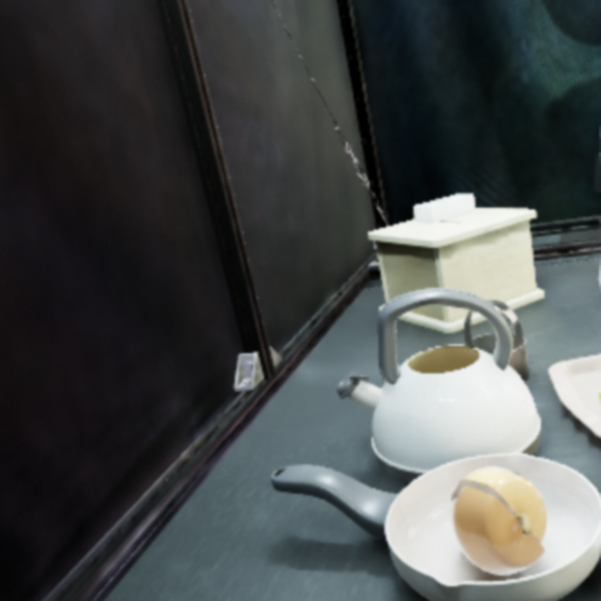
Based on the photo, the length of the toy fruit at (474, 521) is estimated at 2.0 inches.
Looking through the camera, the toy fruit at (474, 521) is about 12.9 inches away.
